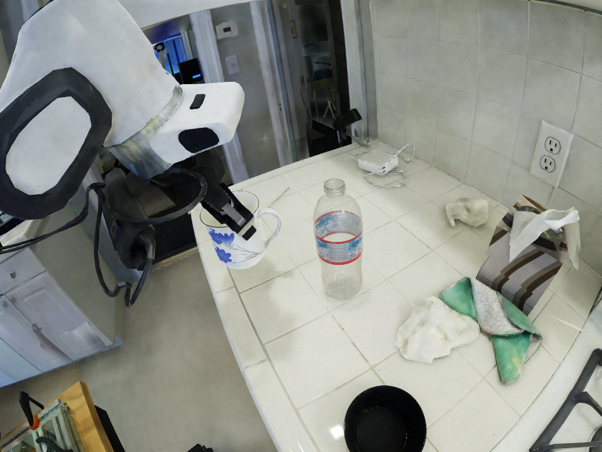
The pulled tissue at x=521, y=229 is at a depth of 28.7 centimetres.
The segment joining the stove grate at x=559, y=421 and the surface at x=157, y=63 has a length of 60.2 centimetres.
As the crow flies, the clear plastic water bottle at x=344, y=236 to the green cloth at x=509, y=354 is 28.5 centimetres.
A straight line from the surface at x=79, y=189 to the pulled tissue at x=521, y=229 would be 190.9 centimetres long.
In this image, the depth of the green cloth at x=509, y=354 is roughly 28.8 centimetres.
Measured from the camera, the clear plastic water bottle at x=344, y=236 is 33.5 centimetres away.
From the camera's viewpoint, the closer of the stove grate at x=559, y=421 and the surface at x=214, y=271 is the stove grate at x=559, y=421.
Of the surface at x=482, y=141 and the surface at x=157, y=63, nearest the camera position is the surface at x=157, y=63.
